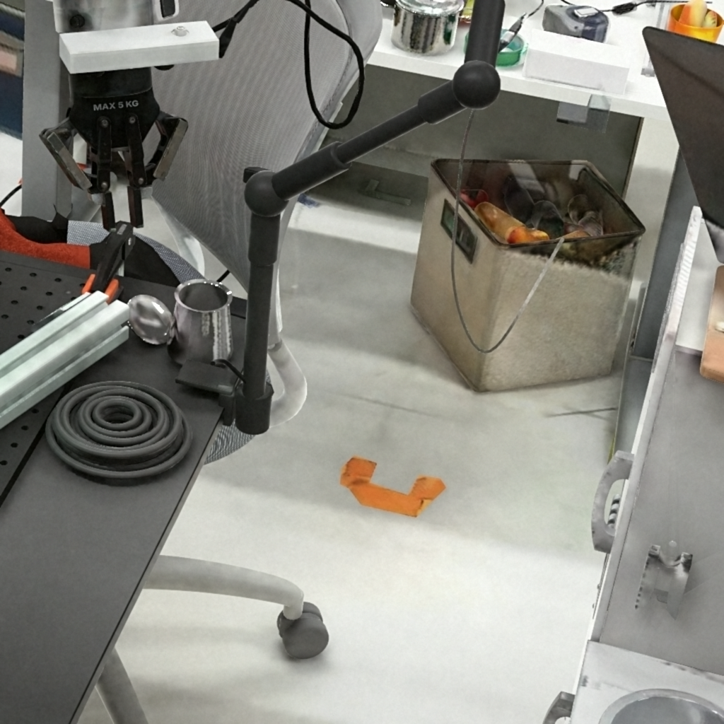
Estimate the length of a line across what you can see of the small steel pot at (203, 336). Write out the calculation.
Actual size: about 5.4 cm
Edge pixels: (171, 322), (230, 322)
Size in the image = 230 - 171 = 59 px
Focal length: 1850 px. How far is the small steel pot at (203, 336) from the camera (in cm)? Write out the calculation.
Distance = focal length * actual size / size in the image = 1850 * 5.4 / 59 = 169.3 cm
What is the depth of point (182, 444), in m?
1.621
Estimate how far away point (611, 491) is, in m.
2.923
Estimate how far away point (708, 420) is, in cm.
176.3
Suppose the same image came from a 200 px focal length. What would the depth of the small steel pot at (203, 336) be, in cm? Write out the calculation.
Distance = focal length * actual size / size in the image = 200 * 5.4 / 59 = 18.3 cm
